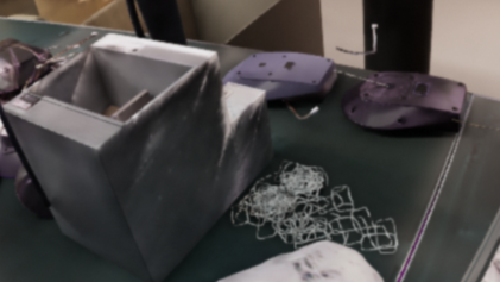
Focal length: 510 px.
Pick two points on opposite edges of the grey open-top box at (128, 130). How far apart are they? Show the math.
Actual size ≈ 19.0 cm
Opposite edges: (58, 67), (222, 214)
Size in the image = √((222 − 58)² + (214 − 67)²) = 220 px
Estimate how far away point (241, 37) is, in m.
1.009
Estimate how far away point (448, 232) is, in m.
0.390
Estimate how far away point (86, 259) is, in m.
0.430
